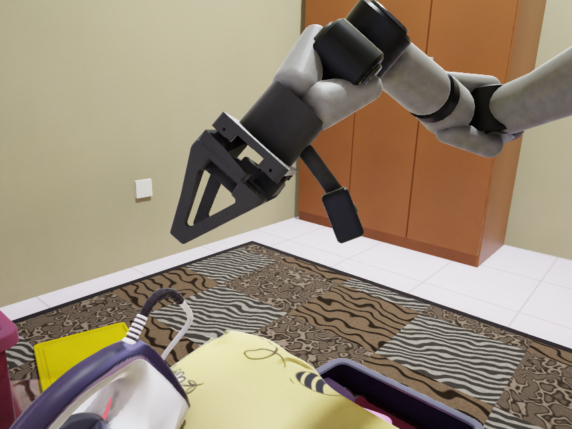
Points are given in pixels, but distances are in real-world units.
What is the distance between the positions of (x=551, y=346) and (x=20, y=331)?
191.8cm

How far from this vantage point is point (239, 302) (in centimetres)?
182.9

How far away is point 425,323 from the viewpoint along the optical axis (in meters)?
1.693

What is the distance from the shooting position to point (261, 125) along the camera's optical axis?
0.338 metres

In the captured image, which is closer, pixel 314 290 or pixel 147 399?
pixel 147 399

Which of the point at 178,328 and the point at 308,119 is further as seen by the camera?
the point at 178,328

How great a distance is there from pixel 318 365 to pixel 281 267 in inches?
32.05

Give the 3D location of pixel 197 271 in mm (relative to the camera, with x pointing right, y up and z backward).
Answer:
(-428, -278, -2124)

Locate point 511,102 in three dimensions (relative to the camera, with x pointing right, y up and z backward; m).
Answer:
(0.286, 0.141, -0.541)

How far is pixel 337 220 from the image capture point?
1.135 feet

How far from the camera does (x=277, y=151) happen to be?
0.342m

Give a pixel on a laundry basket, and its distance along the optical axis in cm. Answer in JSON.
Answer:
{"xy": [351, 374], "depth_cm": 105.7}

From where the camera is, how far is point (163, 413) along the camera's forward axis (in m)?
0.449

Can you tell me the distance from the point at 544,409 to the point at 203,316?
1.184 m

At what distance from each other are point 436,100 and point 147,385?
1.456 feet

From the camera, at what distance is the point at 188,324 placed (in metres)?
0.572

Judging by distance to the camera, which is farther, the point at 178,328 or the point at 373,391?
the point at 178,328

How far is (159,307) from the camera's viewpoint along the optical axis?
5.833 ft
